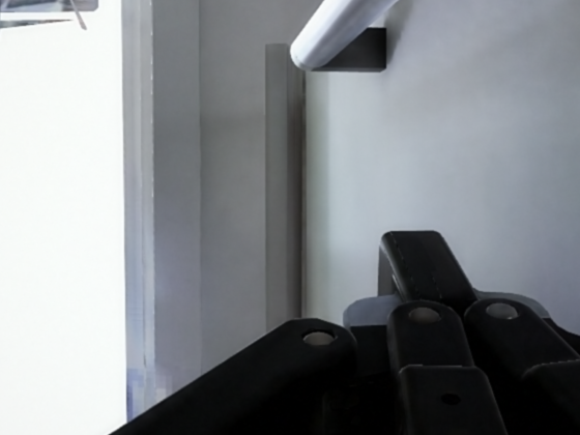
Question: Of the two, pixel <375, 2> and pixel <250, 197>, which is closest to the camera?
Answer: pixel <375, 2>

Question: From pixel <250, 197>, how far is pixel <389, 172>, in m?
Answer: 0.607 meters

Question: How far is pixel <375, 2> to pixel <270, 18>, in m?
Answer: 0.715 meters

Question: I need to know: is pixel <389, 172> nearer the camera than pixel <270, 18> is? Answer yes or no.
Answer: yes

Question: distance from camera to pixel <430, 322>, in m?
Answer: 0.125 meters

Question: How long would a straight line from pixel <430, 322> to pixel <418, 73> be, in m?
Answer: 0.154 meters

